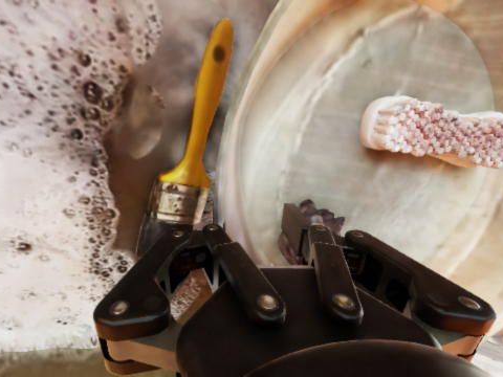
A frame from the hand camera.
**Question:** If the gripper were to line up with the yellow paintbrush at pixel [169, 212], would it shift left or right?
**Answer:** left

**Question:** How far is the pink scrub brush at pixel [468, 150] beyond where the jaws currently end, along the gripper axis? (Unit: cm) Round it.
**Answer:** 5

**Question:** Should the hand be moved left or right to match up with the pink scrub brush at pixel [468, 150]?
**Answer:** right

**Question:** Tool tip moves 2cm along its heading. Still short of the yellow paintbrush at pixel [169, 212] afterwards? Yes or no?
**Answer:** yes

